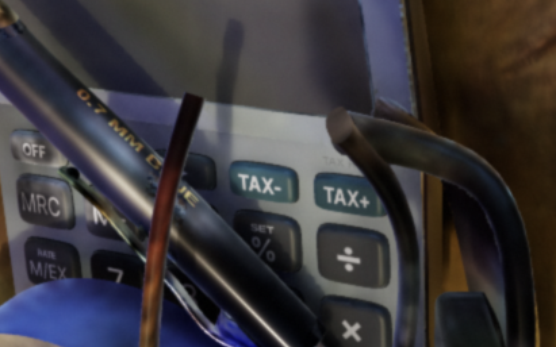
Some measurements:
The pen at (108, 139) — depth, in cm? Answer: About 19.8 cm from the camera.
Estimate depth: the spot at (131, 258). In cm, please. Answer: I'd say 23.2 cm.
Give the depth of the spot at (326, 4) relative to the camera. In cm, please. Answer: I'd estimate 18.5 cm.
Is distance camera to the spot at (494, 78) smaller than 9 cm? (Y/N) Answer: N
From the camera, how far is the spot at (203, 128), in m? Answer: The spot at (203, 128) sits about 0.213 m away.
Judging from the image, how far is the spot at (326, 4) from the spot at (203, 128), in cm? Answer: ~4.0 cm
